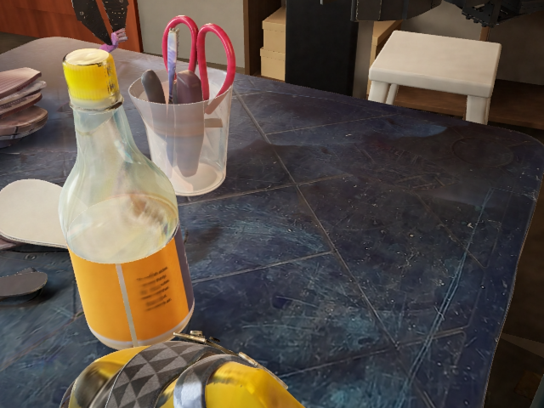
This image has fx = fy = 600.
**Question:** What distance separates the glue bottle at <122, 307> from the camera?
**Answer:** Approx. 18.1 in.

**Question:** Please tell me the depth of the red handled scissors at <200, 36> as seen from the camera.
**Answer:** Approx. 25.1 in.

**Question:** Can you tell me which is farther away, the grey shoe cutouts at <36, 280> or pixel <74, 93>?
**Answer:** The grey shoe cutouts at <36, 280>.

